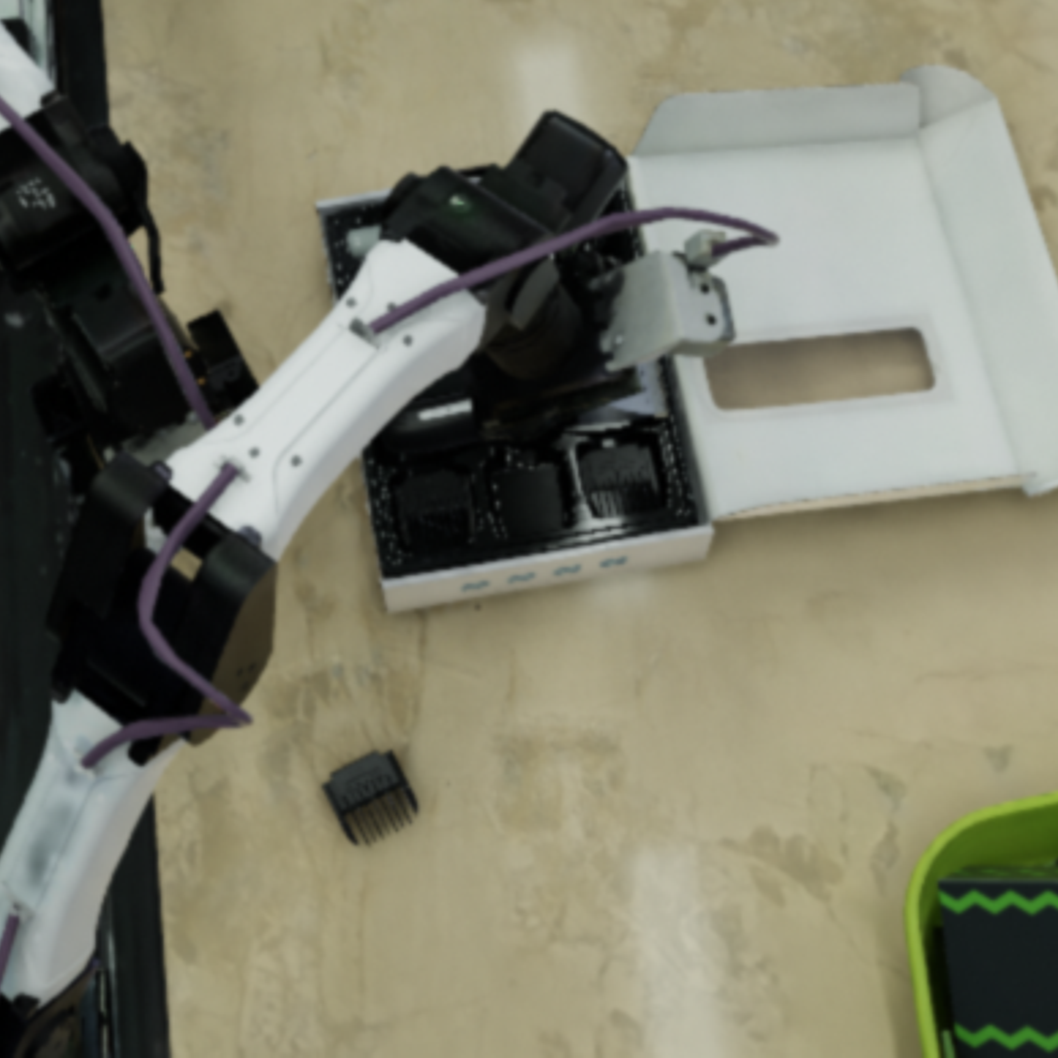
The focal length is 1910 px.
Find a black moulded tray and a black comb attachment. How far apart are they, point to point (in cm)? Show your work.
Black moulded tray: pixel (541, 486), depth ≈ 122.2 cm
Black comb attachment: pixel (603, 467), depth ≈ 121.4 cm
Offset in the image plane ≈ 4.1 cm
Depth offset = 122.2 - 121.4 = 0.8 cm
Total distance = √(offset in the image plane² + depth offset²) = √(4.1² + 0.8²) = 4.2 cm
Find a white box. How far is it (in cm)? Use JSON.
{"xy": [947, 383], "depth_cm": 124.1}
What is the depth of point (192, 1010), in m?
1.158
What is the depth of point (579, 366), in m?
1.097
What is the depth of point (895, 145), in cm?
130.9
